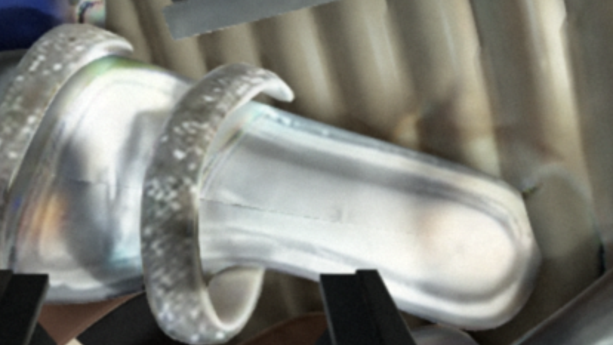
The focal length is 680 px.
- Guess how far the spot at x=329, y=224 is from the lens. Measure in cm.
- 24.1 cm
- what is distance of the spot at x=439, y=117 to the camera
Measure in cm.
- 25.3 cm
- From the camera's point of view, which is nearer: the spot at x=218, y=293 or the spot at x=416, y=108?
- the spot at x=218, y=293
